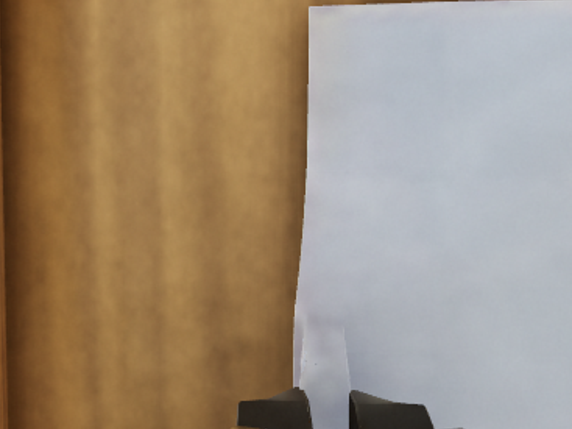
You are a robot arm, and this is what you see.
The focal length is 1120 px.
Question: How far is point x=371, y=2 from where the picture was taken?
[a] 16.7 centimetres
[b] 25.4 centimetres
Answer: [b]

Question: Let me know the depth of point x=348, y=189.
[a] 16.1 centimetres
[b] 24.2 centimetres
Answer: [b]

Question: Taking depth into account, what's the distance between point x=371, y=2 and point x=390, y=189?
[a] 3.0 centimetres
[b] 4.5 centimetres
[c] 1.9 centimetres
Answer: [b]

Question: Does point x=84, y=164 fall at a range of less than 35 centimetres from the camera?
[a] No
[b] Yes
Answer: [b]

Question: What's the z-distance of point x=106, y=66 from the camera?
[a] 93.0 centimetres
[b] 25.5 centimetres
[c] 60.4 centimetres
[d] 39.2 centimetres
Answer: [b]

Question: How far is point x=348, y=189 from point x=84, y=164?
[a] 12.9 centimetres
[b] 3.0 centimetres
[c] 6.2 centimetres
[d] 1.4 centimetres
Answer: [c]

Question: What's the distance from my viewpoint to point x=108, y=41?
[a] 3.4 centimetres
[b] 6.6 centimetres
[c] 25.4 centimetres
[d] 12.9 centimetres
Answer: [c]

